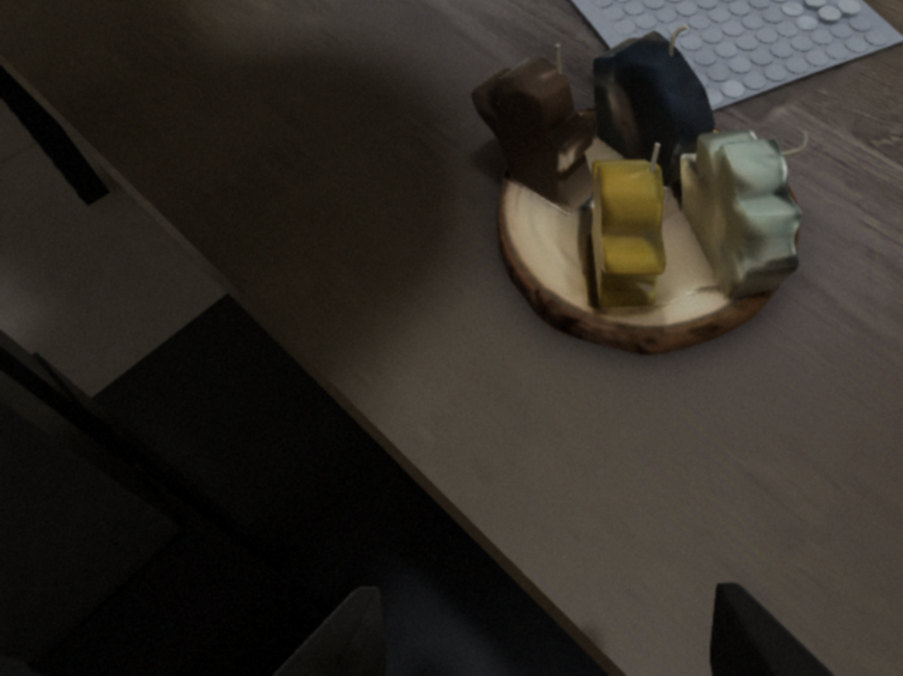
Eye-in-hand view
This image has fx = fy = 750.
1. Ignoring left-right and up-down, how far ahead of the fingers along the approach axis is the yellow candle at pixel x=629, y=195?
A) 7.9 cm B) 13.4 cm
B
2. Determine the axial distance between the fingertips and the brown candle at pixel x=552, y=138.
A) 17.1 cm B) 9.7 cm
A
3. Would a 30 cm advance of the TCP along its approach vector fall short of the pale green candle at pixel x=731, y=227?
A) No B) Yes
A
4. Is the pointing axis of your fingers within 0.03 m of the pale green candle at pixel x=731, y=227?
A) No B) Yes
A
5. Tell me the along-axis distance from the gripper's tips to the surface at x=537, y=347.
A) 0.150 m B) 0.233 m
A
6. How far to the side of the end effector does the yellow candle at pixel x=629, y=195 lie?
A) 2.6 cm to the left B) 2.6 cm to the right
B
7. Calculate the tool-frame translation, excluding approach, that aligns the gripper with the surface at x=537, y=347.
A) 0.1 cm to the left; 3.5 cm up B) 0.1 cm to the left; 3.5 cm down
B
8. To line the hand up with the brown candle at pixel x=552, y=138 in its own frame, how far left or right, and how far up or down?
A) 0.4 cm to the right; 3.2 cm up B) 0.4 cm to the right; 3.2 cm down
A
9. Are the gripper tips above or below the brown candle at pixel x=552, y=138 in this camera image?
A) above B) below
B
